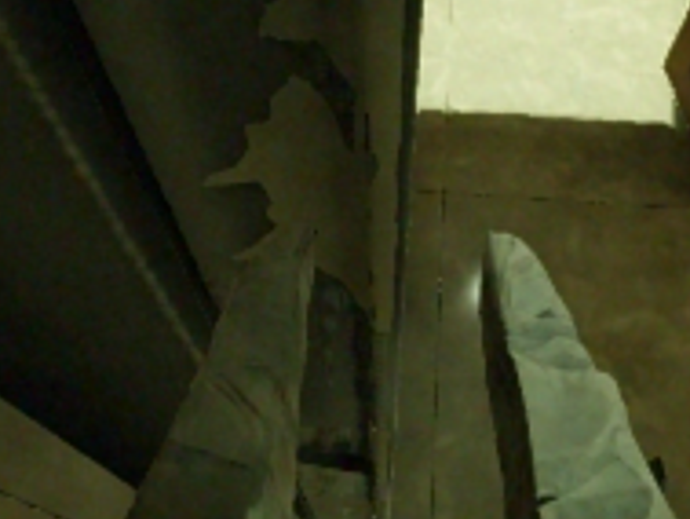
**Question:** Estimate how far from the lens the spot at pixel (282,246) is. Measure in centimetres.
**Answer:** Looks like 11.7 centimetres.

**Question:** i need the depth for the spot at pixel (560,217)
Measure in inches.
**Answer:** Maybe 53.0 inches.

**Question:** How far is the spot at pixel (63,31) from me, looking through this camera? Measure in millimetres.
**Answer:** 127 millimetres, roughly.

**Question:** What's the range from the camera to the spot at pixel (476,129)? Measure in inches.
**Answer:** 57.9 inches, roughly.

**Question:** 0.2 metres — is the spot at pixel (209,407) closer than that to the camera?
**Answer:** yep

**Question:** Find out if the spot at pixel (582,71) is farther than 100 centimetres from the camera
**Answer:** yep

